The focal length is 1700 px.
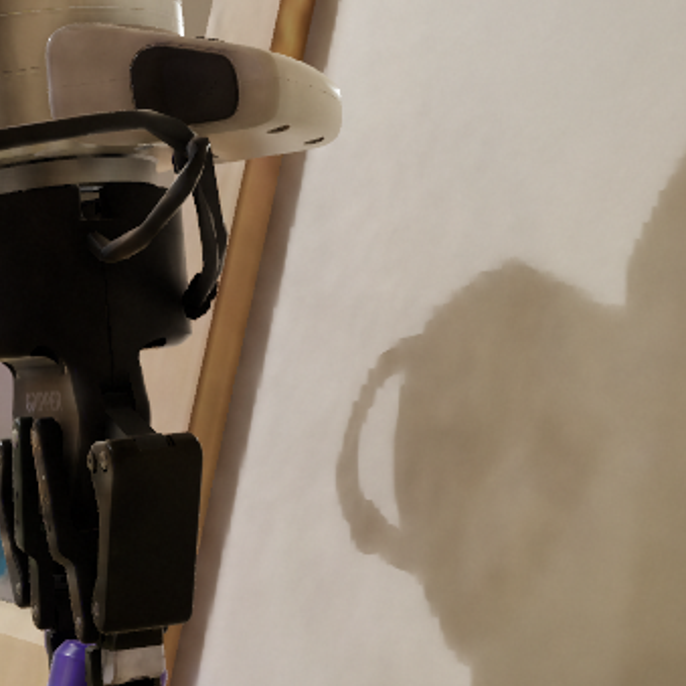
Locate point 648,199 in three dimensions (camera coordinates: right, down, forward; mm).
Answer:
(91, -42, 516)

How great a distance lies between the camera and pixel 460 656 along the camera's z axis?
20.76 inches

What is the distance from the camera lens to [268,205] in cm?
68.1

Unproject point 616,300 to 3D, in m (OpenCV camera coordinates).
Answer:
(0.081, -0.012, 0.516)

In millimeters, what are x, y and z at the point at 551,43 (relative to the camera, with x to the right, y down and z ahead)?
(68, -98, 572)

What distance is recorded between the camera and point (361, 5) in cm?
67.0

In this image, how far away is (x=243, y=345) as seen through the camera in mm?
674

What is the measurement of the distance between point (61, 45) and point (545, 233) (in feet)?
0.545

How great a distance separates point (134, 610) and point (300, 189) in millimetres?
240

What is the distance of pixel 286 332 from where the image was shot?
652 millimetres

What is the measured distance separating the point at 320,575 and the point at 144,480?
14.6 centimetres

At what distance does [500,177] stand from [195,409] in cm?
16.1

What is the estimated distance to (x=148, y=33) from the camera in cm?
48.0

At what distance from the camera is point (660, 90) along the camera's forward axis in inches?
20.67

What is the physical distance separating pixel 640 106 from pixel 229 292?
20.1 cm

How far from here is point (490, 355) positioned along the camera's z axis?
0.554 metres

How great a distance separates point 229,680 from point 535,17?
10.21 inches

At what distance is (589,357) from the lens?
1.699 feet
